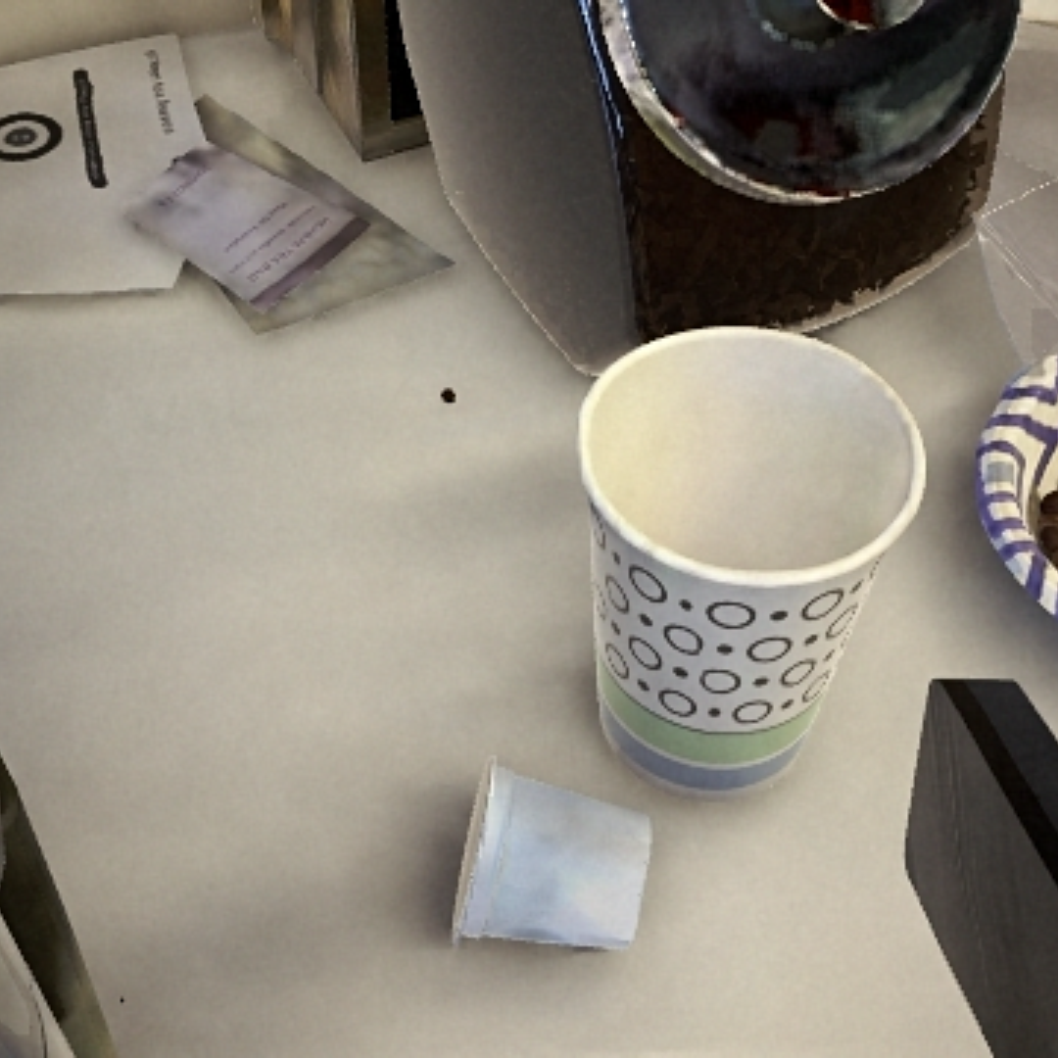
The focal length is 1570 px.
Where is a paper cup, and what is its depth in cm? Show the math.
Position in the image: (783, 483)
Edge pixels: (739, 326), (779, 778)
Size in pixels = sqrt((779 - 739)^2 + (778 - 326)^2) = 454 px
Actual size ≈ 12.8 cm
Depth = focal length * actual size / size in pixels = 1570 * 12.8 / 454 = 44.3 cm
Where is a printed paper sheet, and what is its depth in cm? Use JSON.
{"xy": [13, 157], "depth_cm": 64.3}
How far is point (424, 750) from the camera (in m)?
0.463
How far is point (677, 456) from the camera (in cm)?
43.6
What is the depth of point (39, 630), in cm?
49.7
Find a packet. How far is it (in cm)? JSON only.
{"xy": [348, 274], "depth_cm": 60.0}
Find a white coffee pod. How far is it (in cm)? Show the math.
Position in the image: (571, 856)
Edge pixels: (465, 849), (643, 881)
Size in pixels = sqrt((643 - 465)^2 + (881 - 849)^2) = 181 px
Actual size ≈ 4.6 cm
Depth = focal length * actual size / size in pixels = 1570 * 4.6 / 181 = 39.9 cm
